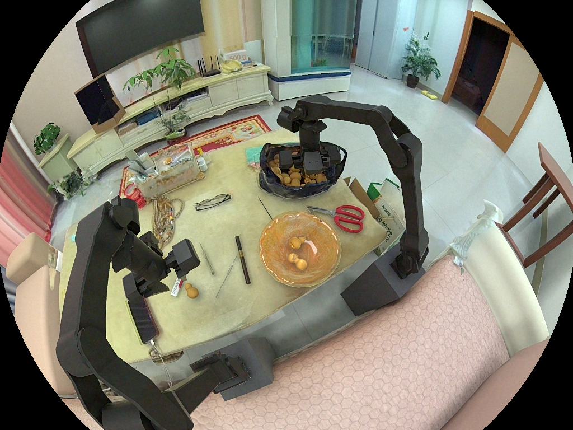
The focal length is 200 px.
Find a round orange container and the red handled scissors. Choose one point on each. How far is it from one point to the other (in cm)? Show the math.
Round orange container: pixel (328, 256), depth ≈ 52.8 cm
Red handled scissors: pixel (341, 219), depth ≈ 62.9 cm
Offset in the image plane ≈ 11.7 cm
Depth offset = 62.9 - 52.8 = 10.1 cm
Total distance = √(offset in the image plane² + depth offset²) = √(11.7² + 10.1²) = 15.5 cm
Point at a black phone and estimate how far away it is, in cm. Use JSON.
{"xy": [144, 327], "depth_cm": 41.7}
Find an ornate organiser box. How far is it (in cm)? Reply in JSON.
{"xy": [160, 183], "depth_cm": 66.8}
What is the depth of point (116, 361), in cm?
9.0
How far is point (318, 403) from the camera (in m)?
0.366
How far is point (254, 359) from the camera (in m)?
0.411
